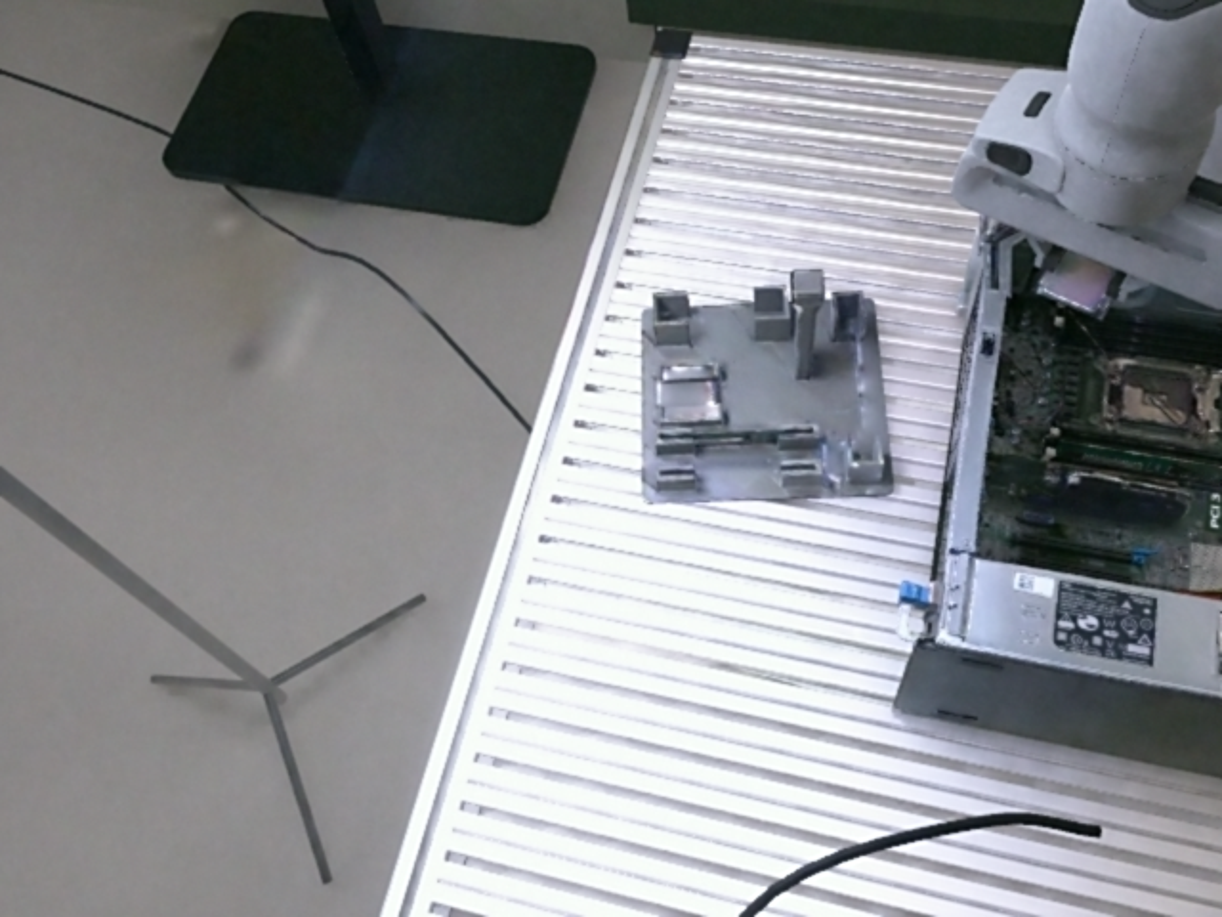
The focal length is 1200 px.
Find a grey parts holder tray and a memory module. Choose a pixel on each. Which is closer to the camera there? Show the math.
Grey parts holder tray: pixel (747, 377), depth ~ 111.8 cm
Memory module: pixel (1095, 455), depth ~ 100.7 cm
Depths: 100.7 < 111.8
Closer: memory module
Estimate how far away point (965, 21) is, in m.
2.03
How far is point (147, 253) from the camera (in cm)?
234.0
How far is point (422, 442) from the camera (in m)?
2.08
